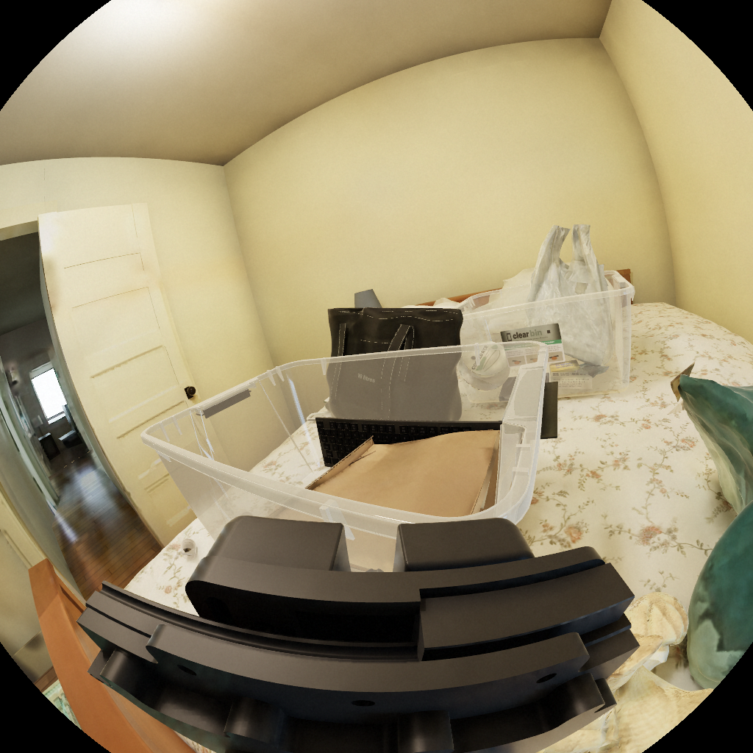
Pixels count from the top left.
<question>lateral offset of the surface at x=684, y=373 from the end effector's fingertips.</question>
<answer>Right: 336 millimetres.</answer>
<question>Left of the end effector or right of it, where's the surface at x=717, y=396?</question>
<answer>Right.</answer>
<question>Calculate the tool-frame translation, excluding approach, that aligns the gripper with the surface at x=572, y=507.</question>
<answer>Right: 310 millimetres, down: 171 millimetres.</answer>
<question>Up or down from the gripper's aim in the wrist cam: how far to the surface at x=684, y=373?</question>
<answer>Up: 75 millimetres.</answer>
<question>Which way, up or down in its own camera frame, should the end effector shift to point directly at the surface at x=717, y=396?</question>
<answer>Up.</answer>
